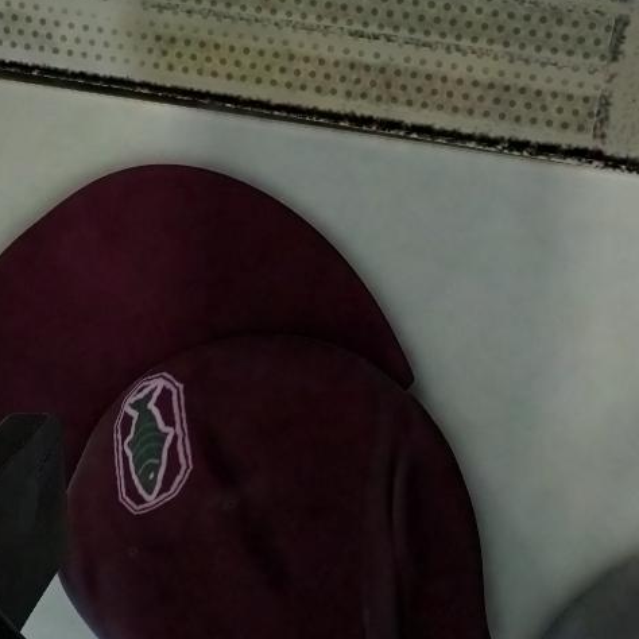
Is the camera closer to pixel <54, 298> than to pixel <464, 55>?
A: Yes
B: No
A
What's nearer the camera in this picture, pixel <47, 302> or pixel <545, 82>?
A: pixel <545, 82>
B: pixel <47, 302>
B
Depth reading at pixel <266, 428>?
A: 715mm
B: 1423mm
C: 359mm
C
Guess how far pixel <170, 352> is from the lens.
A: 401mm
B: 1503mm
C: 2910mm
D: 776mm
A
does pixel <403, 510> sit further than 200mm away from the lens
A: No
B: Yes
B
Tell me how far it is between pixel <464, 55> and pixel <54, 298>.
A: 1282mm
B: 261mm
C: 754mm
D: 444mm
B
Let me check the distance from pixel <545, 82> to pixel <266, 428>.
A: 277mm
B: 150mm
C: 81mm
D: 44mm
A
